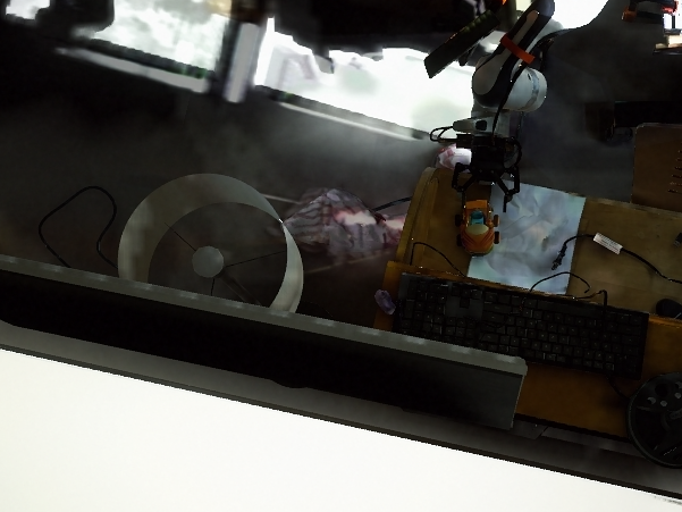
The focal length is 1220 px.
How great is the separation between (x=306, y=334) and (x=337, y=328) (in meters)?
0.039

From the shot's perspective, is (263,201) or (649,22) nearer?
(263,201)

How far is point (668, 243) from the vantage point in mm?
2703

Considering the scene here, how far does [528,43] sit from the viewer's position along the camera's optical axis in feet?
8.247

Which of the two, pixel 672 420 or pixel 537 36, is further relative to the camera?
pixel 537 36

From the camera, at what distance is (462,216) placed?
2766 millimetres

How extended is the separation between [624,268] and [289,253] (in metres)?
0.840

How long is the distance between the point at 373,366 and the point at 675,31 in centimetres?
148.2

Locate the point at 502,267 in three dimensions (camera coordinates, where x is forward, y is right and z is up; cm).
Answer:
(272.5, 35.9, -2.5)

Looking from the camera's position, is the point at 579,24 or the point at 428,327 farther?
the point at 579,24

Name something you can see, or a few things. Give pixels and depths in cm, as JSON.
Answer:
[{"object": "power cord", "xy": [606, 243], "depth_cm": 269.3}, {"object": "orange toy car", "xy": [479, 243], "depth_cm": 269.3}]

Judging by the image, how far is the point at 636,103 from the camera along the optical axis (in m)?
3.414

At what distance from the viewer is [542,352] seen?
7.347 feet

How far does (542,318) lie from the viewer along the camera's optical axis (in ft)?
7.399

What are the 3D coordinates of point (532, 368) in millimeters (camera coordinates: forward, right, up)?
(2259, 354, -207)

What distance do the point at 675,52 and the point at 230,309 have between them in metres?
1.724

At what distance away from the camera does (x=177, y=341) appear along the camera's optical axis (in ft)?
6.213

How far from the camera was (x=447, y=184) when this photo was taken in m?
2.784
